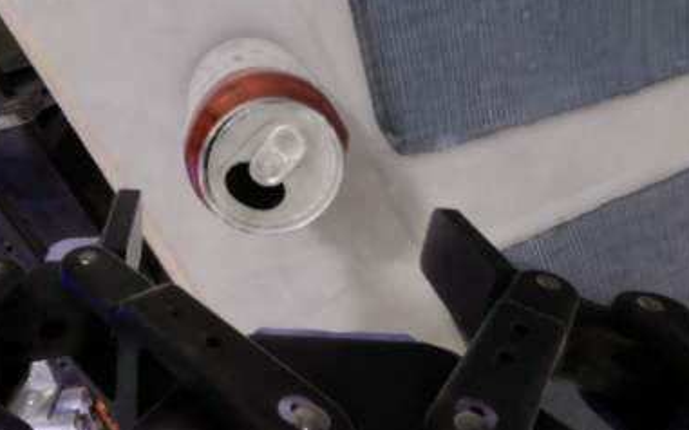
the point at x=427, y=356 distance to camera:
10.4 centimetres.
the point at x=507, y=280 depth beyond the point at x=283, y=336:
4.0 centimetres.
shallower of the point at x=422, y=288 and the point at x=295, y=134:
The point at x=295, y=134.
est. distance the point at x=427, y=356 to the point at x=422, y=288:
29.4 centimetres.
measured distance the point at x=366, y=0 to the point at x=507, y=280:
20.4 centimetres.
